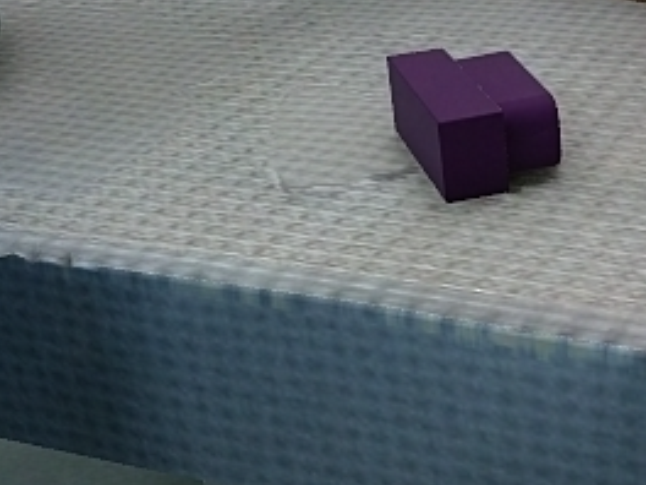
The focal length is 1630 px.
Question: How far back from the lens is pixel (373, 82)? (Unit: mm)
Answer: roughly 589 mm

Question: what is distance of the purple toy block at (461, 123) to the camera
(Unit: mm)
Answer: roughly 477 mm

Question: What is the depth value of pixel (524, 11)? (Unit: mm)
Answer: roughly 637 mm

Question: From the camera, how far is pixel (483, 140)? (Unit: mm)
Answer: roughly 480 mm

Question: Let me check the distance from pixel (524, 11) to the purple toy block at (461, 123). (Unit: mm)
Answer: roughly 174 mm

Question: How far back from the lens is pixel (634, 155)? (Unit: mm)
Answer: roughly 503 mm

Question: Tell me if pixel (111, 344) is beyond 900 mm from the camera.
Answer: no

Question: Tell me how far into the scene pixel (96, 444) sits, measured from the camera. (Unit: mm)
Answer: roughly 520 mm

